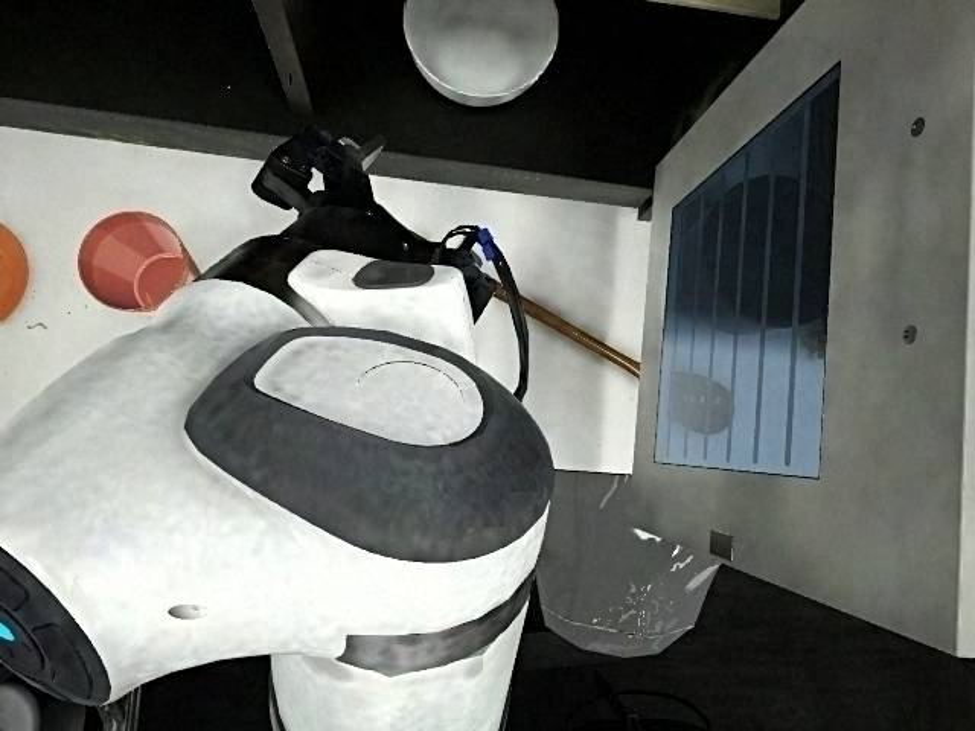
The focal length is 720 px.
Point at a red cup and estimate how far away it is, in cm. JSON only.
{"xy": [111, 267], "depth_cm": 57.2}
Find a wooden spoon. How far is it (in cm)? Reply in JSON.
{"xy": [594, 346], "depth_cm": 63.5}
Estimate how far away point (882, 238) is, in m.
0.280
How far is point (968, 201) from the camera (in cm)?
23.8
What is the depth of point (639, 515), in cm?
52.9
